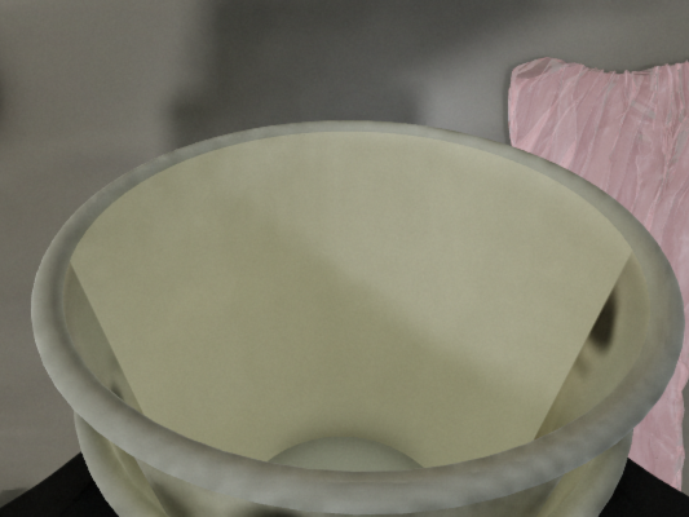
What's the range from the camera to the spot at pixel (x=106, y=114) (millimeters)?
262 millimeters or so.

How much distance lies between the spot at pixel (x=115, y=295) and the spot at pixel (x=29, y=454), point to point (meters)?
Looks like 0.310 meters.

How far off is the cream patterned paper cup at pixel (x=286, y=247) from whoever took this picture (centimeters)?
About 11.0 centimeters.

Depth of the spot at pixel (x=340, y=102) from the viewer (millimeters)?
I'd say 265 millimeters.

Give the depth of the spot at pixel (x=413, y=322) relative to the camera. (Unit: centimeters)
Roughly 11.8 centimeters.

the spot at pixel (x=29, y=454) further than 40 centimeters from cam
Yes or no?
No.

